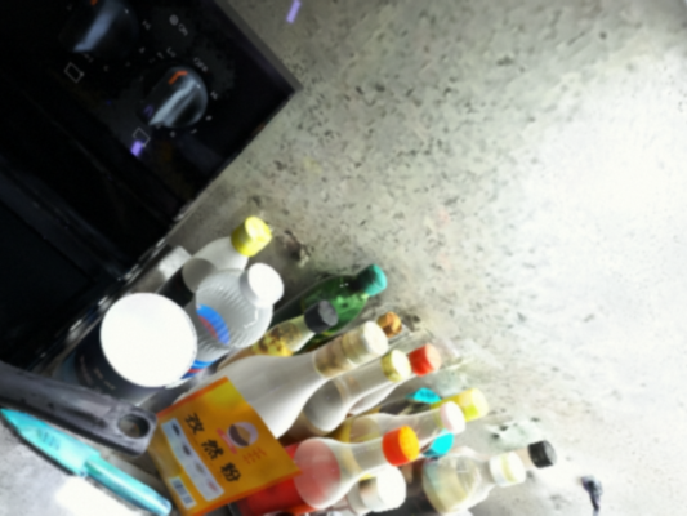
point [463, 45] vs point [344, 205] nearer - Point [463, 45]
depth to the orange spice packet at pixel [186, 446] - 426 mm
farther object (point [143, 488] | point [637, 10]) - Point [143, 488]
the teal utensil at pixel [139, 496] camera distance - 423 mm
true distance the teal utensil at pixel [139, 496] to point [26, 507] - 94 mm
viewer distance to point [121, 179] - 433 mm
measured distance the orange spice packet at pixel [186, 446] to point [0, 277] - 237 mm
